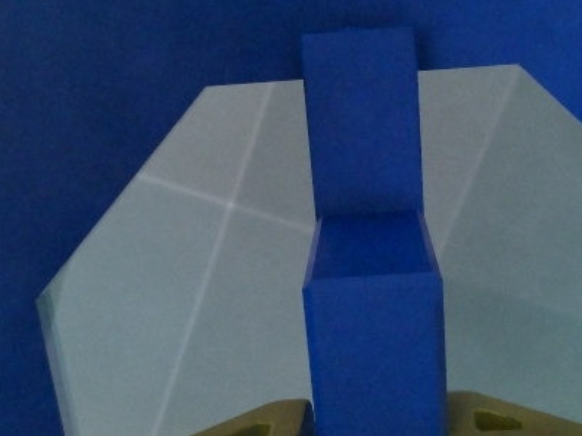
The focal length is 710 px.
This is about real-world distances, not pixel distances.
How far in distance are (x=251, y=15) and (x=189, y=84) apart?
0.039 feet

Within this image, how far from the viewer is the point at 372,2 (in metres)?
0.09

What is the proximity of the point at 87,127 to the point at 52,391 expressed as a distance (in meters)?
0.04

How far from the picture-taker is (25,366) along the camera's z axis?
0.11m

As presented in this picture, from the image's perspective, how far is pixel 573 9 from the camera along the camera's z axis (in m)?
0.09

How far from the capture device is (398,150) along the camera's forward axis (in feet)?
0.29

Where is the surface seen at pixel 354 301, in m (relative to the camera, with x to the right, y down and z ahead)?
(0.006, 0.008, 0.070)

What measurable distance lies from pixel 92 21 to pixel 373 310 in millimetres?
52

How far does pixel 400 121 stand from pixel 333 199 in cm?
1.3

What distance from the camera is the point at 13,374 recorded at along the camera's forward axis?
107mm

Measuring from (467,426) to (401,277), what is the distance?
0.02 meters

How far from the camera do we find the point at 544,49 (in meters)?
0.09

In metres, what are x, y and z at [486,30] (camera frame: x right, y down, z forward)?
(0.024, -0.023, 0.087)

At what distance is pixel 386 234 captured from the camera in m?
0.08

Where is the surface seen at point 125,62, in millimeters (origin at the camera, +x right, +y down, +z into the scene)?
(-21, -20, 92)

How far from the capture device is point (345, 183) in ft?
0.29

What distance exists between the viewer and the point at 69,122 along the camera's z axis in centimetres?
9.5
